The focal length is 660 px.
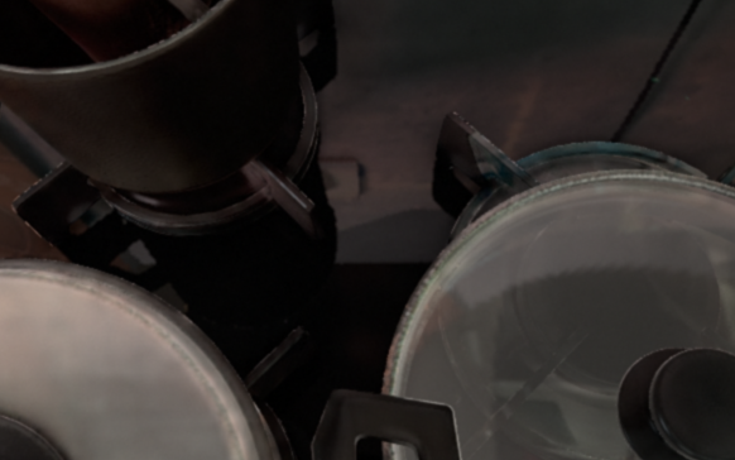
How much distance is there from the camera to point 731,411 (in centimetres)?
21.8

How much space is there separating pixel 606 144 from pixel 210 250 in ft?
0.79

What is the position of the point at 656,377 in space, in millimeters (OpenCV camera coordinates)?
(102, 52, 228)

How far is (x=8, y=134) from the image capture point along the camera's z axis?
41.9 centimetres

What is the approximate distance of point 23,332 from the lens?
19.1 cm

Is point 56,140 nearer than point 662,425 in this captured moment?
No

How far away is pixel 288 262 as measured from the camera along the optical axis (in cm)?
38.2

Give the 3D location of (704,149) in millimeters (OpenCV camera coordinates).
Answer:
(205, -48, 405)

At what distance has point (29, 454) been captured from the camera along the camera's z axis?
0.564ft

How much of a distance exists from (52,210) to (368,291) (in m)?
0.18

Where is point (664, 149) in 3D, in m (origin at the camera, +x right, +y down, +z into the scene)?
(0.182, -0.048, 0.406)

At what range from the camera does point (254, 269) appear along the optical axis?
1.247ft

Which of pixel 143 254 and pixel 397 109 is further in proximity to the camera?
pixel 397 109

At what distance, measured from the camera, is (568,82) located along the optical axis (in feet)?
1.40

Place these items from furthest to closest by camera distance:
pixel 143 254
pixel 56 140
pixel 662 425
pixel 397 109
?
pixel 397 109 > pixel 143 254 > pixel 56 140 > pixel 662 425

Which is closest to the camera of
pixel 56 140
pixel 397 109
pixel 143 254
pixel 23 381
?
pixel 23 381

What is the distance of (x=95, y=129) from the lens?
0.27m

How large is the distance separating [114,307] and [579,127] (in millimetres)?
312

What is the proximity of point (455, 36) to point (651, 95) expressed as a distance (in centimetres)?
13.0

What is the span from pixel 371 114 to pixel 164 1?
0.584 feet

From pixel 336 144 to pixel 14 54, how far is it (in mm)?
178

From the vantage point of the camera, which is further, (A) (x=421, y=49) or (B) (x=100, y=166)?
(A) (x=421, y=49)

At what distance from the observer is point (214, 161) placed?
0.31 m
